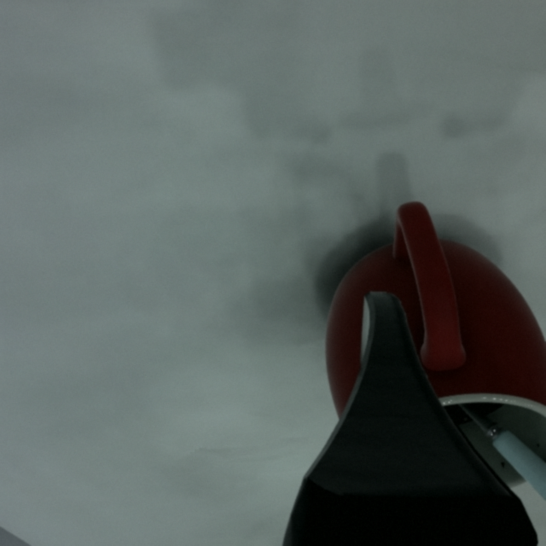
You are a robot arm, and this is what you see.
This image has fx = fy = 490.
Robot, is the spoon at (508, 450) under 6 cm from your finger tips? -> No
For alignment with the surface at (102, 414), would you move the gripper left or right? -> Left, judging by the image.
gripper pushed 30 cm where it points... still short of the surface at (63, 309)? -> No
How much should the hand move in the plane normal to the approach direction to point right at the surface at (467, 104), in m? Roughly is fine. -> In the tool frame, pointing the fingers straight at the surface at (467, 104) calls for a shift of 0.02 m to the right and 0.03 m up.
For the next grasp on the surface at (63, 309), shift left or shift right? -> Pretty sure it's left.
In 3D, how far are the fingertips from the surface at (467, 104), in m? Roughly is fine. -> 0.10 m.
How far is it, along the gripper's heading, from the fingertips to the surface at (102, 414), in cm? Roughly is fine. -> I'd say 14 cm.
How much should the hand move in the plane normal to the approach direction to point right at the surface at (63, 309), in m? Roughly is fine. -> Move 0.16 m to the left and 0.08 m down.
